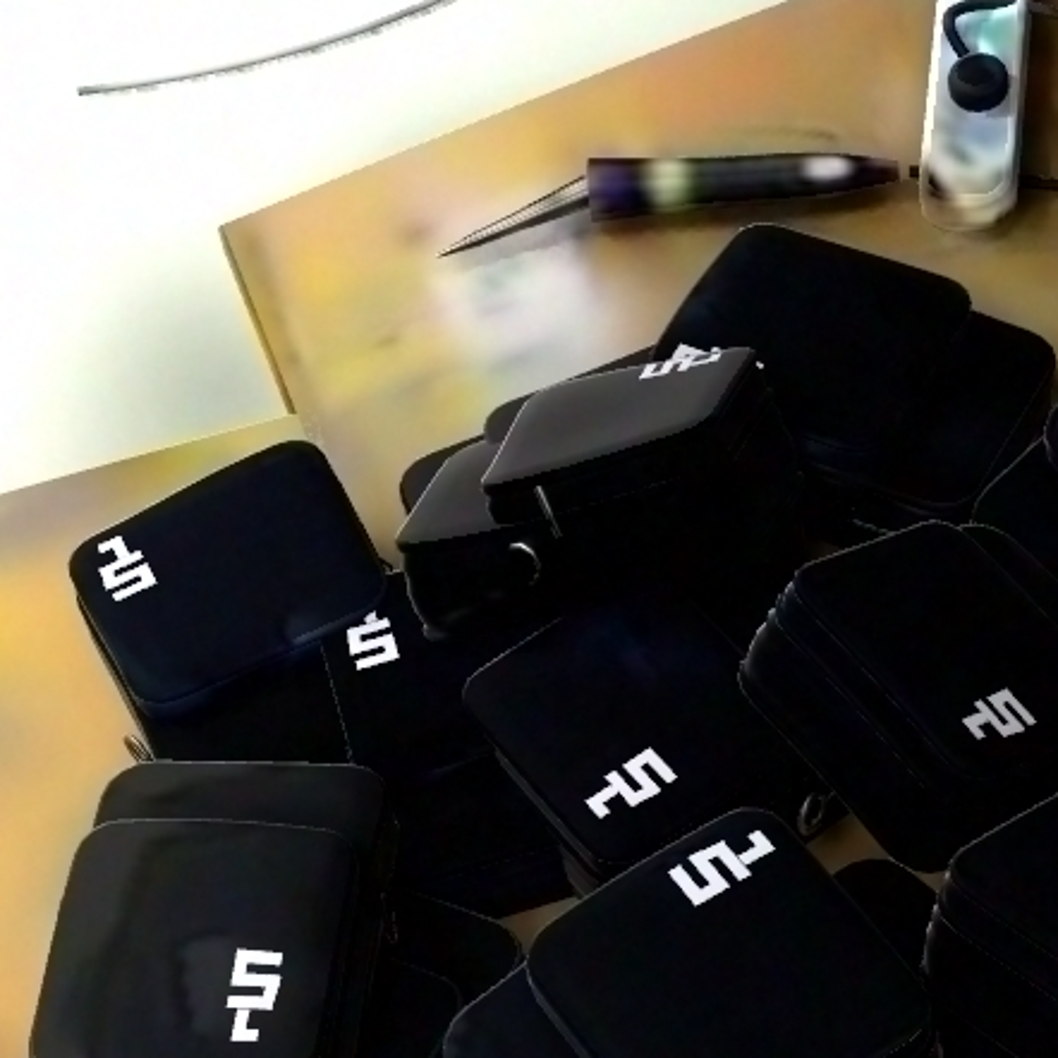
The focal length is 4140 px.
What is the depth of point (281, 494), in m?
1.98
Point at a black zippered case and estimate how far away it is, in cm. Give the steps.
Position in the image: (171, 917)
Endpoints: (48, 955), (373, 975)
Apparent size = √((373 - 48)² + (975 - 955)²) = 326 px
Actual size ≈ 13.8 cm
Distance = focal length · actual size / apparent size = 4140 · 13.8 / 326 = 175.3 cm
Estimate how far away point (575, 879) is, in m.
1.88
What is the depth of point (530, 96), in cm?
223.7
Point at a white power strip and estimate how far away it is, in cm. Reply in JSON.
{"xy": [961, 187], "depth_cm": 212.2}
